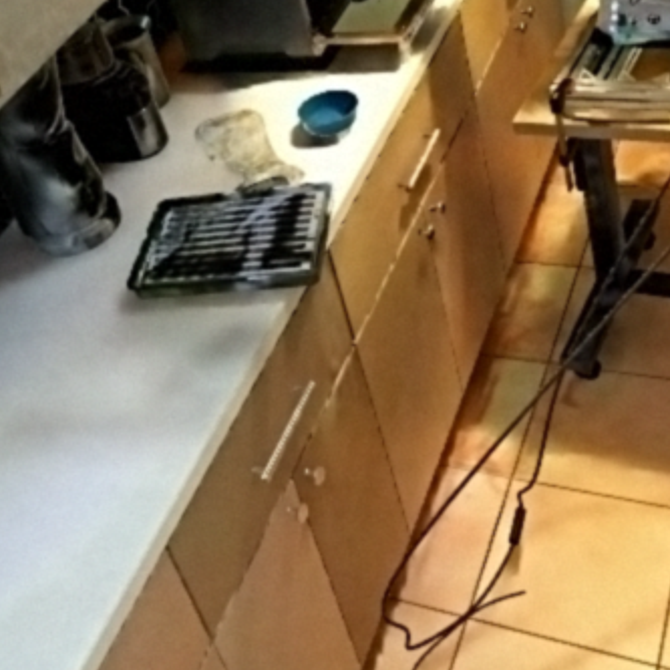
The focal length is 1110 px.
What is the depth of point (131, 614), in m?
1.380
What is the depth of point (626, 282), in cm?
267.3
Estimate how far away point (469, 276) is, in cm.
252.7
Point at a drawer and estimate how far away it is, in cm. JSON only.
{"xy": [479, 11], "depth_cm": 249.9}
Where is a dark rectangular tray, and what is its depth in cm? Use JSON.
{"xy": [248, 284], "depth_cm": 174.7}
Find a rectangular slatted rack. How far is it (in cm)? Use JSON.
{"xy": [238, 246], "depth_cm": 181.9}
